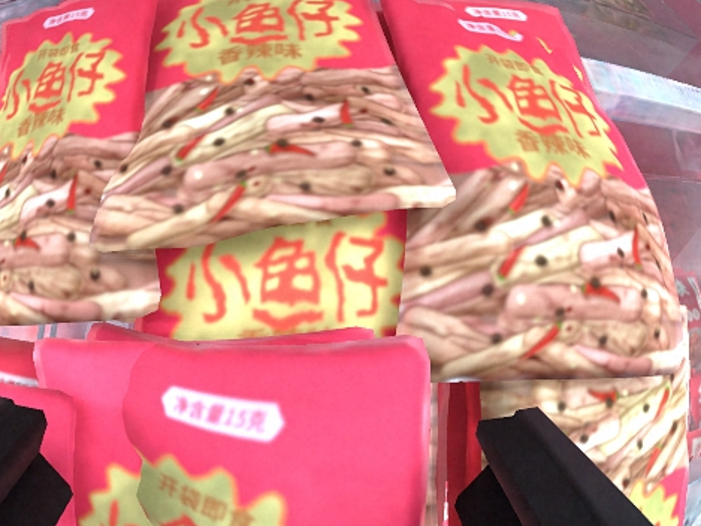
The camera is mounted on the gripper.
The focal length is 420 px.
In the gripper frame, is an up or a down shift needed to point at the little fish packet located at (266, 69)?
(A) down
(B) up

(B)

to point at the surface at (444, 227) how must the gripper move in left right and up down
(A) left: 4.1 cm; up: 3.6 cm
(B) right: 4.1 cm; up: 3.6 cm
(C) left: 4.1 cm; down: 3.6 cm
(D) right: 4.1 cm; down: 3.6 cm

(B)

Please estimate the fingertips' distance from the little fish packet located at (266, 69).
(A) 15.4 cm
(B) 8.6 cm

(B)

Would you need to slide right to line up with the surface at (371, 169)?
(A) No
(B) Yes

(B)

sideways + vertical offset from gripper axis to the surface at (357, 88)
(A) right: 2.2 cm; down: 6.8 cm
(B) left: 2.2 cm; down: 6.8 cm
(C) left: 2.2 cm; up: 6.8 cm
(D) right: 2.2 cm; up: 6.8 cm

(D)

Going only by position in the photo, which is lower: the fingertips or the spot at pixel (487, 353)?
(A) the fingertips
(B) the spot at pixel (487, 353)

(A)

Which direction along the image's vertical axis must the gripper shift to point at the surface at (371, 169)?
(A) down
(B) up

(B)

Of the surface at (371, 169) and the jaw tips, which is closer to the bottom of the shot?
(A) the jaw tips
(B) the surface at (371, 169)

(A)

